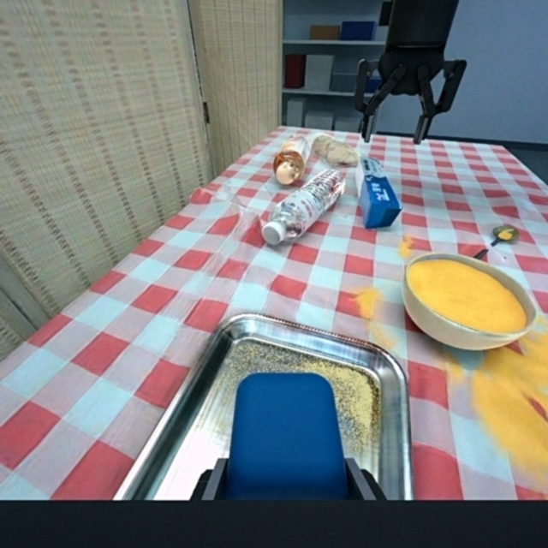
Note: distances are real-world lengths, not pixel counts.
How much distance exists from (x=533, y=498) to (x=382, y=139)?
34.63 inches

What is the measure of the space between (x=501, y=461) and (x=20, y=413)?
0.38 meters

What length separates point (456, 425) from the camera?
0.23 metres

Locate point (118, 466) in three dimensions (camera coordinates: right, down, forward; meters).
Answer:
(-0.113, 0.140, 0.201)

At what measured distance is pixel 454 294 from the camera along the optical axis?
10.88 inches

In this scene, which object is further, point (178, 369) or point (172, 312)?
point (172, 312)

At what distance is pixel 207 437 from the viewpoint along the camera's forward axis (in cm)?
21.5

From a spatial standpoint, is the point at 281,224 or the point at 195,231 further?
the point at 195,231

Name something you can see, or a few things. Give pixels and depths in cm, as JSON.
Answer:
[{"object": "drink bottle", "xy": [290, 151], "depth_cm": 54.5}, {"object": "water bottle", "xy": [295, 216], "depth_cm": 38.5}, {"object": "toothpaste box", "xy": [372, 172], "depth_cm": 51.4}]

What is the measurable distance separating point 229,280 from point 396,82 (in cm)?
35.4

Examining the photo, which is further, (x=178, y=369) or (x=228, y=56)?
(x=228, y=56)

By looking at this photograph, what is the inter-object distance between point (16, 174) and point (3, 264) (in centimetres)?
13.7

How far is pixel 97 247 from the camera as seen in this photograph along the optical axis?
1.718ft

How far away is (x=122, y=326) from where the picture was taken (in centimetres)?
29.7

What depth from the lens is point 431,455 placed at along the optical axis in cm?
20.4

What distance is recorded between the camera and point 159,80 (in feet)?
1.65

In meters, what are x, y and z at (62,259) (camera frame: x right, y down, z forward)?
(-0.371, -0.026, 0.483)

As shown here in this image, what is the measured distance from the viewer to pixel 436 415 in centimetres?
22.8
